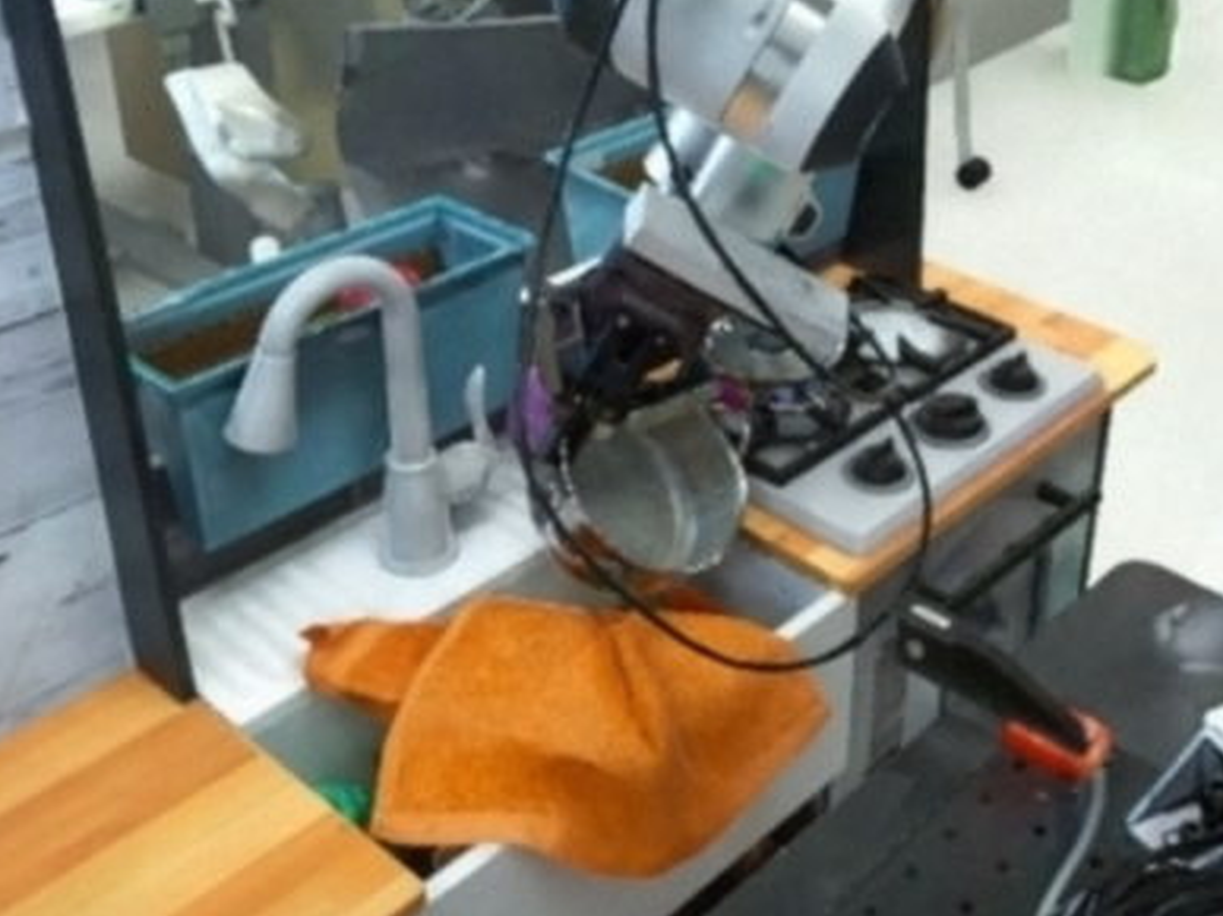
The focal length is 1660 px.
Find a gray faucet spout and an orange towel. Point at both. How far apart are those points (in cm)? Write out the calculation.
Gray faucet spout: pixel (244, 431), depth ~ 89.9 cm
Orange towel: pixel (475, 699), depth ~ 89.4 cm
Gap across the image ~ 19.1 cm
Depth gap = 89.9 - 89.4 = 0.5 cm
Distance = sqrt(gap across the image**2 + depth gap**2) = sqrt(19.1**2 + 0.5**2) = 19.1 cm
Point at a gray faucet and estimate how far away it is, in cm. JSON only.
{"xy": [409, 497], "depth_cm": 99.9}
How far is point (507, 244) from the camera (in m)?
1.07
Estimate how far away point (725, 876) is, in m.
1.20
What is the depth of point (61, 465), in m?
0.87
